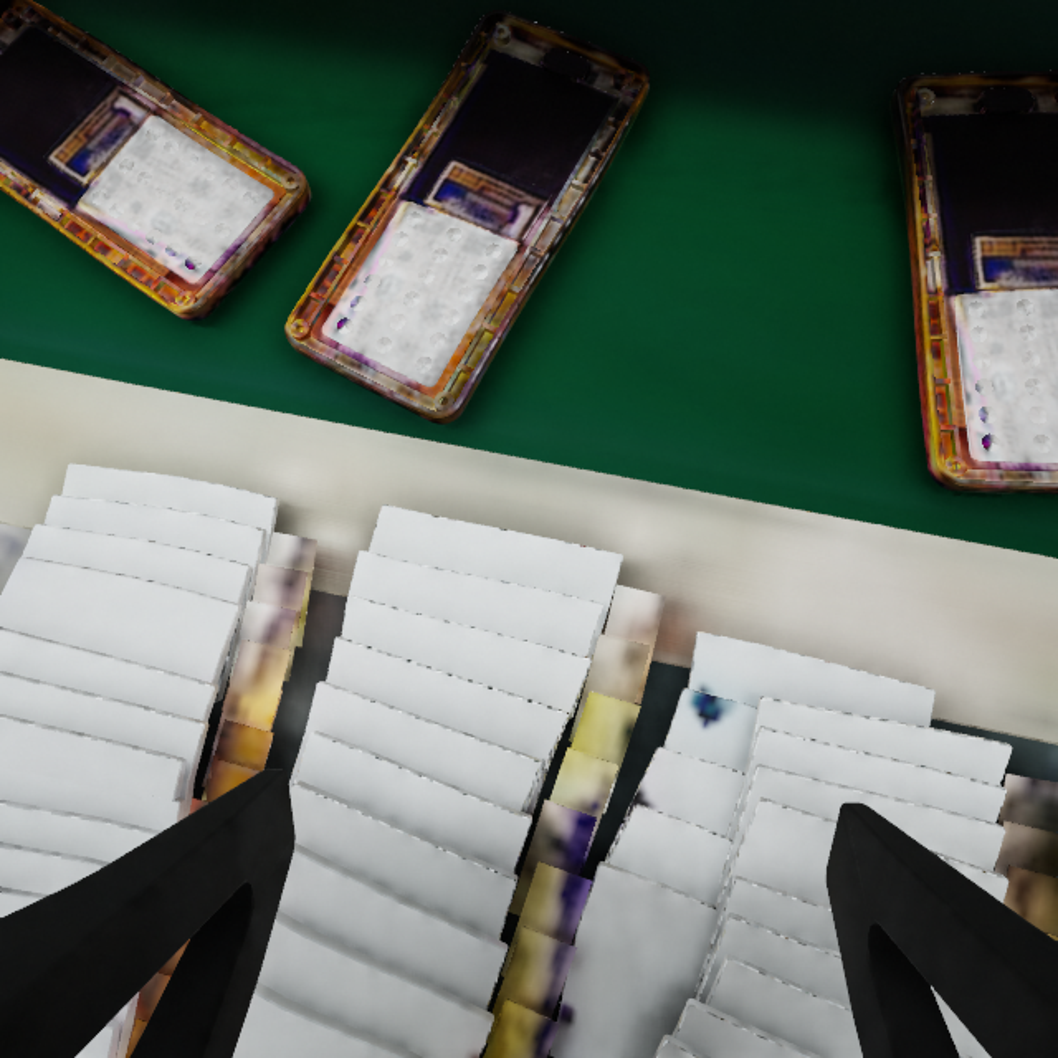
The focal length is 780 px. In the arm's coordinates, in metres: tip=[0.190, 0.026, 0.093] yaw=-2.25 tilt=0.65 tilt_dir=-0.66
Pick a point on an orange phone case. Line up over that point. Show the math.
Orange phone case: at (131, 144)
Spot straight below the gripper: (560, 781)
Gap right in the picture ≈ -0.134 m
Gap up in the picture ≈ 0.171 m
Picture right, in the arm's axes = (cos(yaw), sin(yaw)) = (cos(-2.25), sin(-2.25)) = (-0.628, -0.778)
Picture up, in the arm's axes = (-sin(yaw), cos(yaw)) = (0.778, -0.628)
Move = gap right × picture right + gap up × picture up = -0.134 × (-0.628, -0.778) + 0.171 × (0.778, -0.628) = (0.217, -0.003) m
Target = tip + move = (0.190, 0.026) + (0.217, -0.003) = (0.407, 0.023) m
Length of the move = √(0.217² + (-0.003)²) = 0.217 m
Already lined up (within 0.02 m)? 0.217 ≥ 0.02, so no
